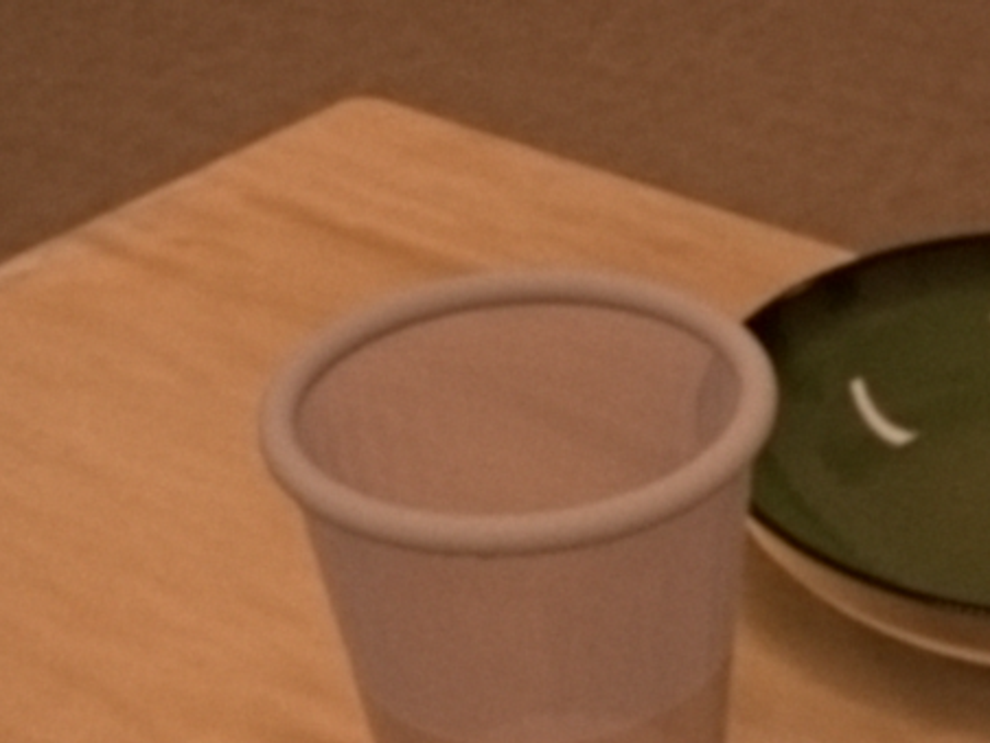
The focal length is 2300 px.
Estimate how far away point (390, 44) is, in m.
2.033
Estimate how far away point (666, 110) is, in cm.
191.3
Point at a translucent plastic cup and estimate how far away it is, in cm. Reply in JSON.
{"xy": [454, 522], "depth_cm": 43.5}
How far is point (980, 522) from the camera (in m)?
0.635
